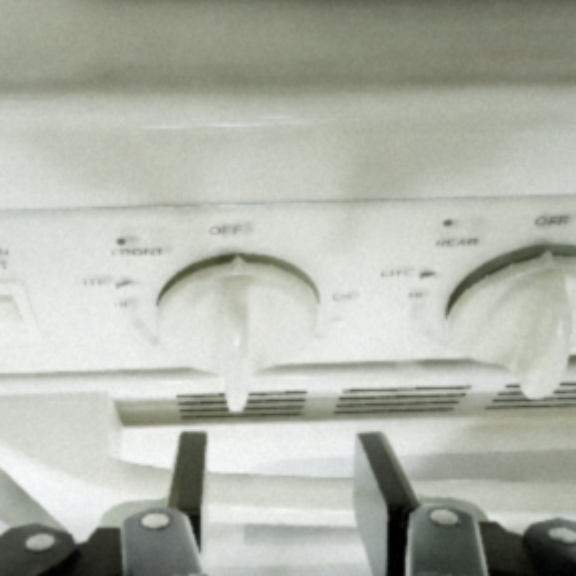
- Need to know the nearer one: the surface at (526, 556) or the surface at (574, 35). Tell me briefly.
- The nearer one is the surface at (526, 556).
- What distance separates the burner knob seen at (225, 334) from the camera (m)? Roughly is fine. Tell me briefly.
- Close to 0.21 m.
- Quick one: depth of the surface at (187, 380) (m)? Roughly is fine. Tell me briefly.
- I'd estimate 0.28 m.
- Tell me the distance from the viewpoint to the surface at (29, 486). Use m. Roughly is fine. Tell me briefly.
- I'd say 0.41 m.
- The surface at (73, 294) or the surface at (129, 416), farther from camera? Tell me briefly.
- The surface at (129, 416) is farther.
